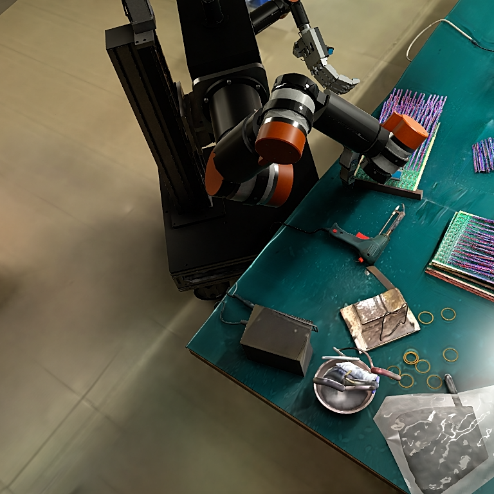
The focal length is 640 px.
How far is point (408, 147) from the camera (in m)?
1.266
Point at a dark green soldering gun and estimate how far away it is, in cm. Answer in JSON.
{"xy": [356, 242], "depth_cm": 161.8}
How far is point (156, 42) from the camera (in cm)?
176.3
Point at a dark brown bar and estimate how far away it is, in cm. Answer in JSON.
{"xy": [374, 186], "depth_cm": 171.9}
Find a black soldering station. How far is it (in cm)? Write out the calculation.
Position in the image: (276, 343)
Edges: (245, 329), (313, 350)
Apparent size = √((313 − 245)² + (350 − 329)²) = 71 px
Real size ≈ 16.8 cm
Distance = focal length × real size ÷ apparent size = 640 × 16.8 ÷ 71 = 151.4 cm
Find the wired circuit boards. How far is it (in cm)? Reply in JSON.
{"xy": [484, 256], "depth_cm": 149.1}
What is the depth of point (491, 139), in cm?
172.0
